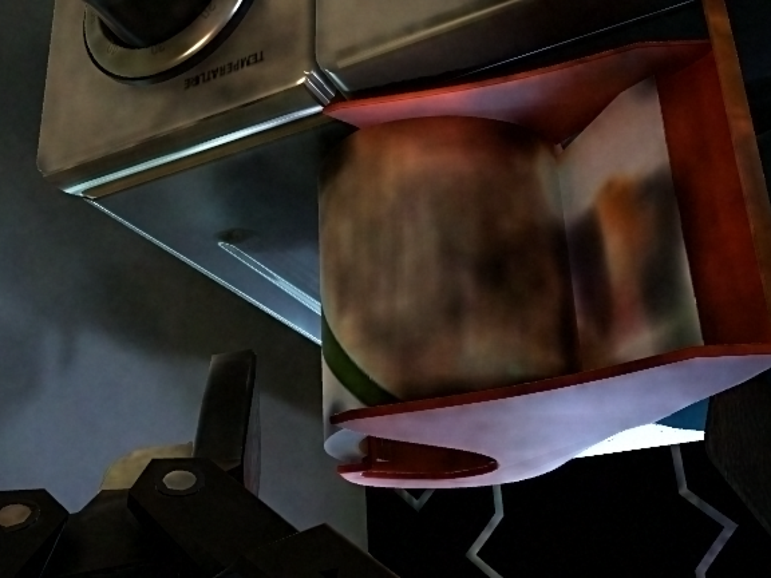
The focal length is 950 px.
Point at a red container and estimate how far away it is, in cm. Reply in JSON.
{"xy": [593, 316], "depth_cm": 16.0}
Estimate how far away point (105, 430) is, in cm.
32.2
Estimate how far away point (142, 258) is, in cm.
36.4
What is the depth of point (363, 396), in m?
0.16
